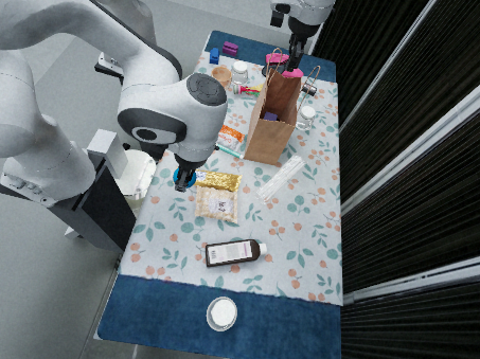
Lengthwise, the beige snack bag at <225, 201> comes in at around 12.5 cm.
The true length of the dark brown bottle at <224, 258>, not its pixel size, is 15.0 cm.
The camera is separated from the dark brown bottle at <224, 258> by 74.2 cm.
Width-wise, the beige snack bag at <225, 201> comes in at 8.7 cm.
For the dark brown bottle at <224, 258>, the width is 6.0 cm.
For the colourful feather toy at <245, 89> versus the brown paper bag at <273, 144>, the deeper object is the colourful feather toy.
